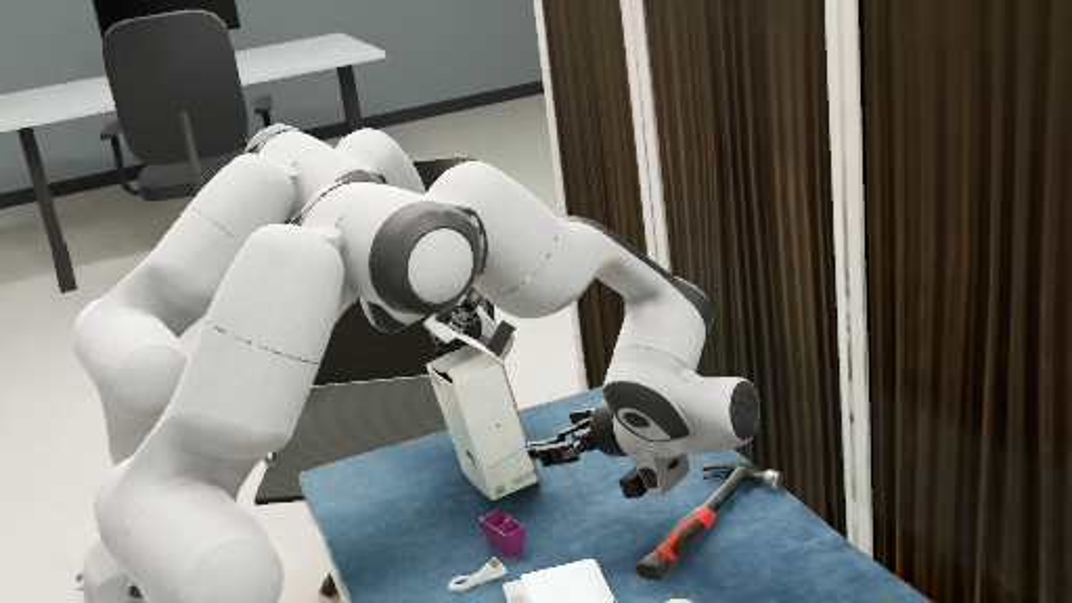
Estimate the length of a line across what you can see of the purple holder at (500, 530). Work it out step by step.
Physical size ≈ 7.2 cm
Endpoints: (479, 517), (523, 546)
Size in the image = √((523 − 479)² + (546 − 517)²) = 53 px
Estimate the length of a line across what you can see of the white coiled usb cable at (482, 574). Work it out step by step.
Physical size ≈ 7.3 cm
Endpoints: (455, 590), (502, 564)
Size in the image = √((502 − 455)² + (590 − 564)²) = 54 px
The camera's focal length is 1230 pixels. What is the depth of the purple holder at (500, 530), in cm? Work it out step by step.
Depth = focal length × physical size ÷ size in the image = 1230 × 7.2 ÷ 53 = 167.1 cm
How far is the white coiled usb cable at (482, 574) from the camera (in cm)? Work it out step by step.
Depth = focal length × physical size ÷ size in the image = 1230 × 7.3 ÷ 54 = 166.3 cm
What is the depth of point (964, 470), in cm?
156.4
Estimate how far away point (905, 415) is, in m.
1.615
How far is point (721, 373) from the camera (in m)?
2.017
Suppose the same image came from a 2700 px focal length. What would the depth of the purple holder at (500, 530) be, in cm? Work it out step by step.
Depth = focal length × physical size ÷ size in the image = 2700 × 7.2 ÷ 53 = 366.8 cm
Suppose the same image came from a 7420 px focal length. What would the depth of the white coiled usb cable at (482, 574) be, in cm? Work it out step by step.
Depth = focal length × physical size ÷ size in the image = 7420 × 7.3 ÷ 54 = 1003.1 cm
